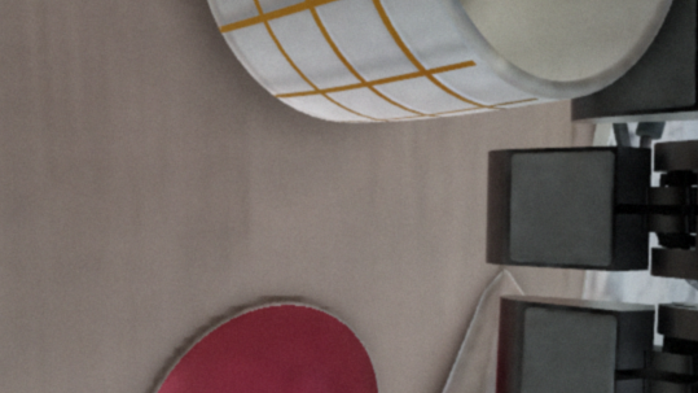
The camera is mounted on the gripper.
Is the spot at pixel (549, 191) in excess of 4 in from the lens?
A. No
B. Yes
B
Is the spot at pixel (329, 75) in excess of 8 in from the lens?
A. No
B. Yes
A
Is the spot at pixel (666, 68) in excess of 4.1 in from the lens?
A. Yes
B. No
A
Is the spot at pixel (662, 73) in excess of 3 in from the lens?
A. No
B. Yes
B
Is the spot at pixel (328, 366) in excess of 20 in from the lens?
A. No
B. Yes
A
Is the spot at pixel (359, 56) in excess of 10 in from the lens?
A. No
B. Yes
A
